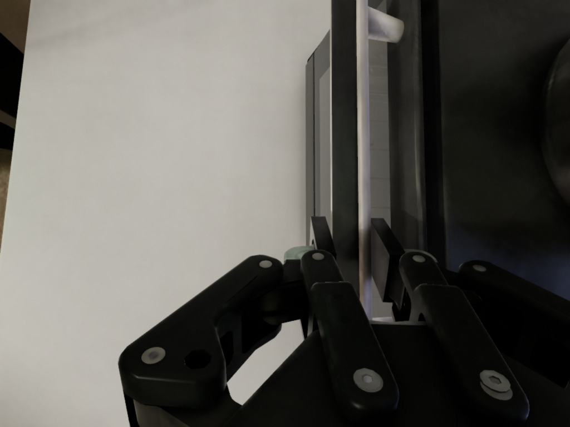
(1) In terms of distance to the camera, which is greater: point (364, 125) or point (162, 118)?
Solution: The farther one is point (162, 118).
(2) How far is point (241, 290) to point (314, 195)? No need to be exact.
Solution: About 0.22 meters.
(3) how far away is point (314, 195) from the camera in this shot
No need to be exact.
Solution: It's about 0.32 meters away.
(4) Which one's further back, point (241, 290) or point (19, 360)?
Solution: I'd go with point (19, 360).
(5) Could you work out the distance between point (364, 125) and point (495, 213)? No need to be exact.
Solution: 0.08 meters or so.
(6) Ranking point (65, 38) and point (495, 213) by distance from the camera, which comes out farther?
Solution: It would be point (65, 38).
